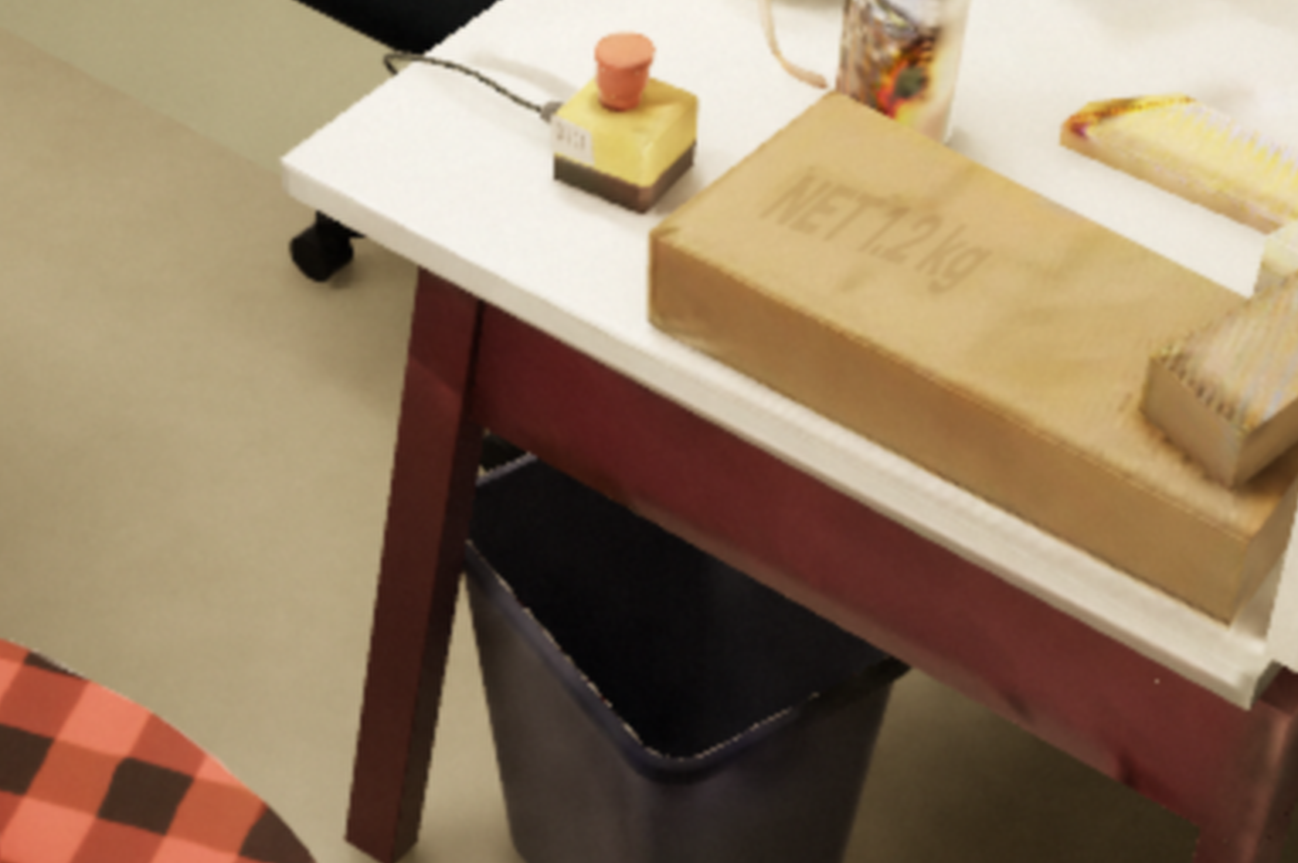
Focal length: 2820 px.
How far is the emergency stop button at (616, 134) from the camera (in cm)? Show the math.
Real span ≈ 9.7 cm
Endpoints: (569, 186), (665, 81)
Span in the image = √((665 − 569)² + (186 − 81)²) = 142 px
Distance from the camera = focal length × real span ÷ span in the image = 2820 × 9.7 ÷ 142 = 192.6 cm
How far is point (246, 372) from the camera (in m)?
2.813
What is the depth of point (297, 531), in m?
2.669
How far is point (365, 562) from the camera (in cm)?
265.0
